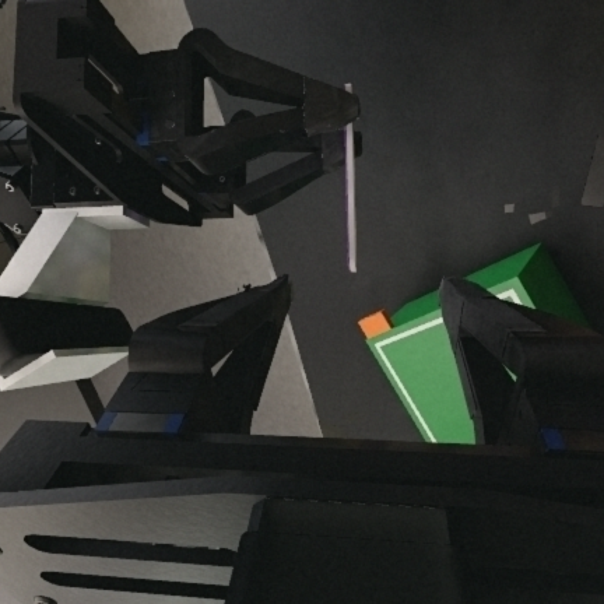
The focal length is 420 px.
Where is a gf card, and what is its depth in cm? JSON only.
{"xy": [353, 245], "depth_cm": 18.6}
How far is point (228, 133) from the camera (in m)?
0.17
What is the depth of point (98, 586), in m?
0.09
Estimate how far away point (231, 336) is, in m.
0.12
